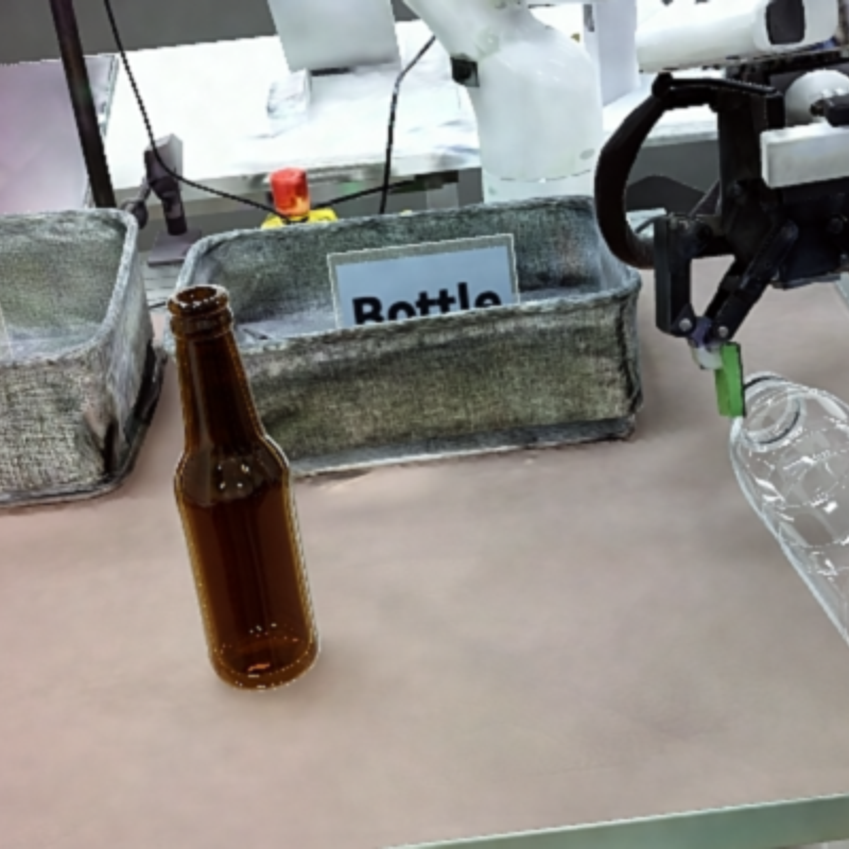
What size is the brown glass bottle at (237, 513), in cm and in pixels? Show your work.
Real size ~ 19.2 cm
Edge pixels: (199, 284), (267, 689)
Size in the image = sqrt((267 - 199)**2 + (689 - 284)**2) = 411 px
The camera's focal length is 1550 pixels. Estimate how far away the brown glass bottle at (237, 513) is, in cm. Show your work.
Depth = focal length * real size / size in the image = 1550 * 19.2 / 411 = 72.4 cm
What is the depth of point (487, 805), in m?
0.647
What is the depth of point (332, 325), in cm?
108.6
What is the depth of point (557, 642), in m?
0.747
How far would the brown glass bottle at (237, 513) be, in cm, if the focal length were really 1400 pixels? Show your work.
Depth = focal length * real size / size in the image = 1400 * 19.2 / 411 = 65.4 cm
